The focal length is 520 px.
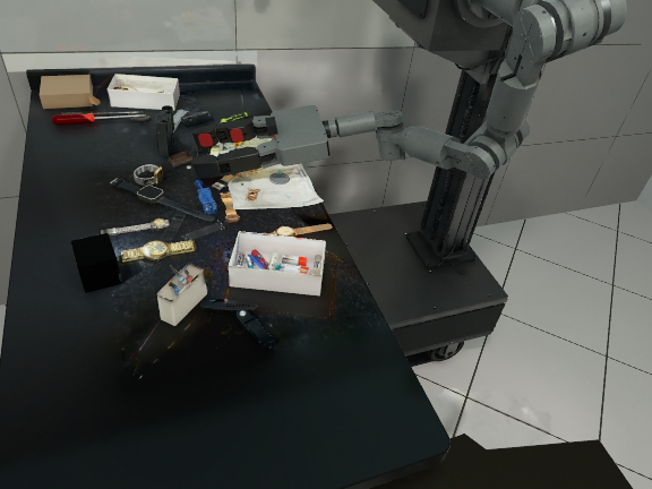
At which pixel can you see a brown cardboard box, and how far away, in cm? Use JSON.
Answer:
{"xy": [73, 89], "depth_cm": 141.2}

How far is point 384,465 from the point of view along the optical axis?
0.755 meters

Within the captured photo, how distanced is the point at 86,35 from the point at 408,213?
3.666 feet

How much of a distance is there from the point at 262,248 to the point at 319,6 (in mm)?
897

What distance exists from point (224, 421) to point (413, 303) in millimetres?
864

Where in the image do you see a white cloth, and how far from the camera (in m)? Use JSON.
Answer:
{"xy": [300, 196], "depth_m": 1.218}

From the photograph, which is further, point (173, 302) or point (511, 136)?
point (511, 136)

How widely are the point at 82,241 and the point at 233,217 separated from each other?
0.294 metres

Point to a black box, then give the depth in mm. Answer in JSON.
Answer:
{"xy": [89, 254], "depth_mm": 936}

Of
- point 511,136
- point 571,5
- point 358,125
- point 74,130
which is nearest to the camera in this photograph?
point 571,5

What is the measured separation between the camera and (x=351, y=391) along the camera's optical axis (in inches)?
33.26

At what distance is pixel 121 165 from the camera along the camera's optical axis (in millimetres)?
1248

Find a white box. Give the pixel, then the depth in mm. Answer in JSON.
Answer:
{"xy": [154, 101], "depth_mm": 1438}

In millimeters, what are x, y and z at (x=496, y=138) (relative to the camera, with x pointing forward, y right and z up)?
(1037, 345, 214)

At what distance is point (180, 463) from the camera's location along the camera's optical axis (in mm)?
740

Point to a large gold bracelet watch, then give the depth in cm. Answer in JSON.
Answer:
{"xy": [159, 247], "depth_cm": 104.0}

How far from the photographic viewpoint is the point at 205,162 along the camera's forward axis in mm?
1153

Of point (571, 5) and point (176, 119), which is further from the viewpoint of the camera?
point (176, 119)

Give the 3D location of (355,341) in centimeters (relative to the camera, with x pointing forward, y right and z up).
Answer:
(92.1, 5.3, -17.1)

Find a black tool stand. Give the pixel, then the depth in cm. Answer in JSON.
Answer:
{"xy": [165, 131], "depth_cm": 125.1}

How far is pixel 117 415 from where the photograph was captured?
30.94 inches

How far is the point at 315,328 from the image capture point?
3.067ft

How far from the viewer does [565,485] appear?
1.090 metres
